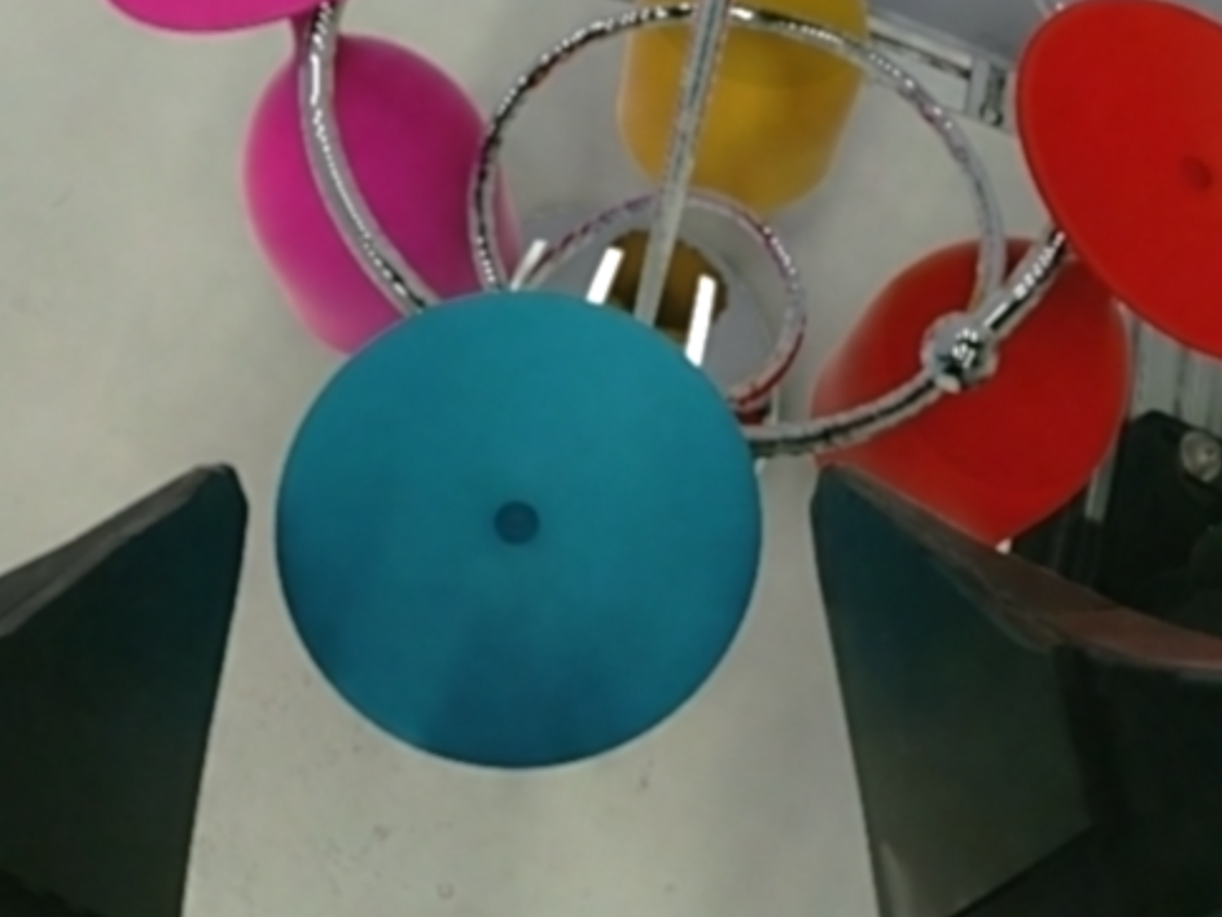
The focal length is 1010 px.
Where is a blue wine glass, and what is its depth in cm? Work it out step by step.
Position in the image: (429, 540)
Endpoints: (275, 530), (763, 530)
Size in the image = 763 - 275 = 488 px
Physical size: about 7.5 cm
Distance = focal length * physical size / size in the image = 1010 * 7.5 / 488 = 15.5 cm
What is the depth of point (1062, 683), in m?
0.076
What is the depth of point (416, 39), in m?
0.439
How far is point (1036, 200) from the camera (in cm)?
41.7
